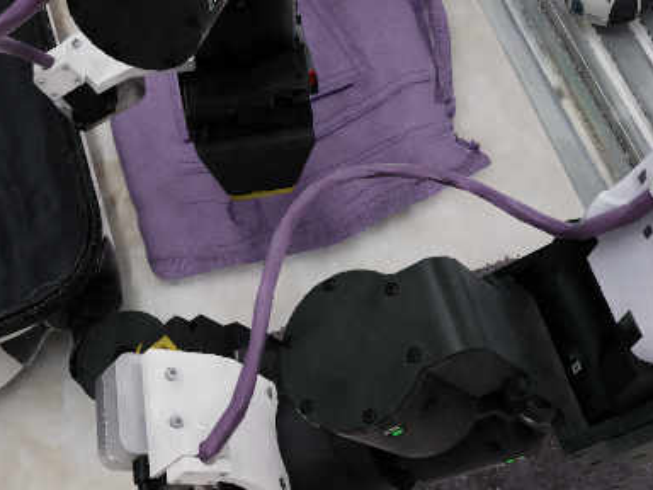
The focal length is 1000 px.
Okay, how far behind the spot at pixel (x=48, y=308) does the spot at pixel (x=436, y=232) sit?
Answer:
0.111 m
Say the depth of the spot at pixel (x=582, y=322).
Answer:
0.373 m
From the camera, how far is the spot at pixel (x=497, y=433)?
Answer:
0.388 m
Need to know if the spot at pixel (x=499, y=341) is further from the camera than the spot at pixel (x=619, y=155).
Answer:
no
